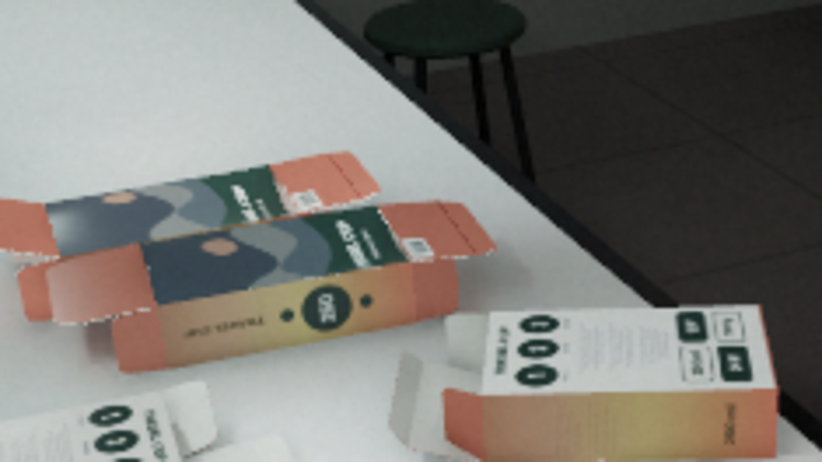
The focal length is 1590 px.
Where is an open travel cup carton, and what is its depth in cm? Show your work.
Location: (225, 295)
Endpoints: (59, 322), (496, 249)
Size in pixels = sqrt((496 - 59)^2 + (322 - 249)^2) = 443 px
Actual size ≈ 32.6 cm
Depth = focal length * actual size / size in pixels = 1590 * 32.6 / 443 = 117.0 cm
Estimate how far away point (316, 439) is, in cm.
108.2
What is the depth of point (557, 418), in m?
1.029
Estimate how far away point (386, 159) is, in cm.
153.6
